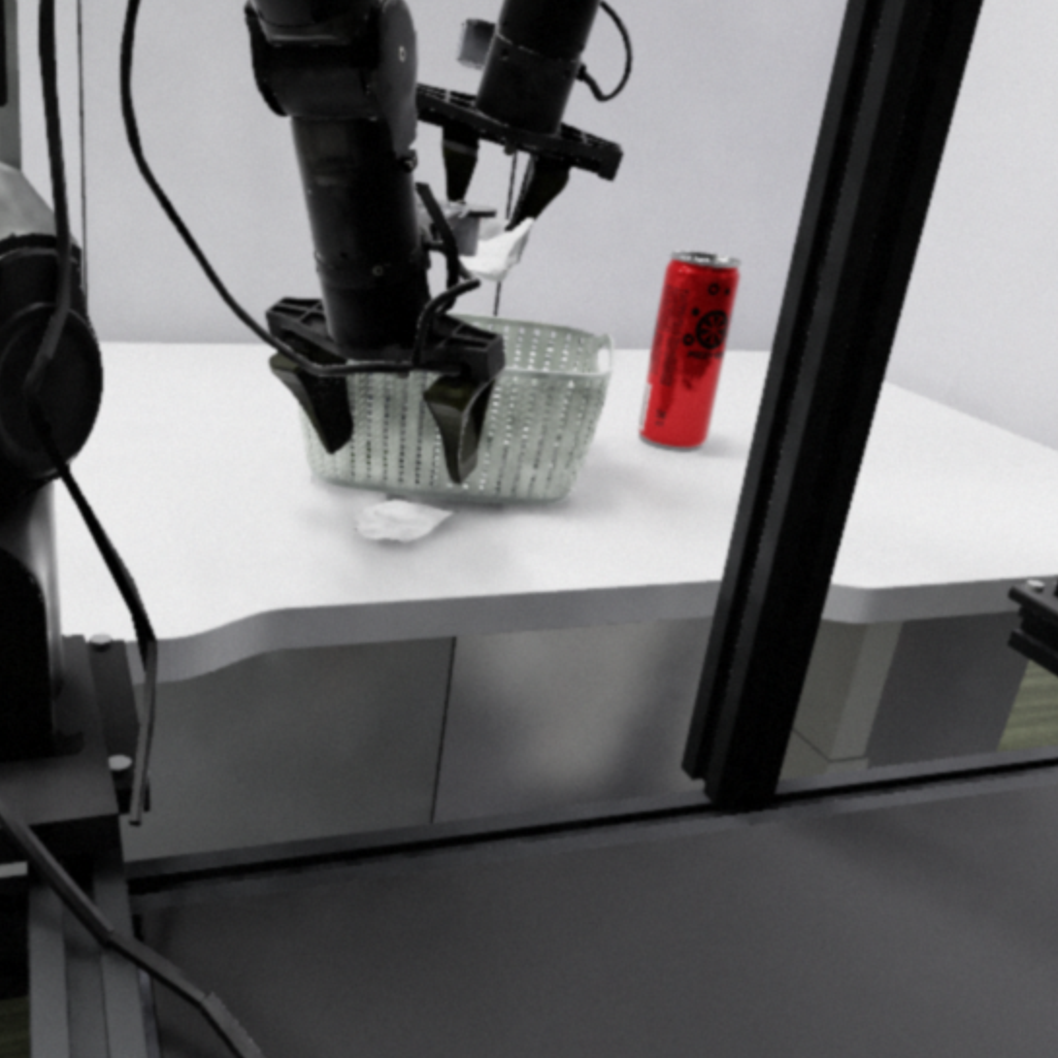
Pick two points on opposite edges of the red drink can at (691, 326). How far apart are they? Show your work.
Actual size ≈ 15.5 cm
Opposite edges: (667, 450), (707, 252)
Apparent size = √((707 - 667)² + (450 - 252)²) = 202 px
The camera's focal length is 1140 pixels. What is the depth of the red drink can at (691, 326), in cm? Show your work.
Depth = focal length × actual size / apparent size = 1140 × 15.5 / 202 = 87.5 cm
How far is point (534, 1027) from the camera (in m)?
0.356
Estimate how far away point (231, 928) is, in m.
0.383
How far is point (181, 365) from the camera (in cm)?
100.6
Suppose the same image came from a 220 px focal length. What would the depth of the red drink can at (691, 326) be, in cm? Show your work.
Depth = focal length × actual size / apparent size = 220 × 15.5 / 202 = 16.9 cm
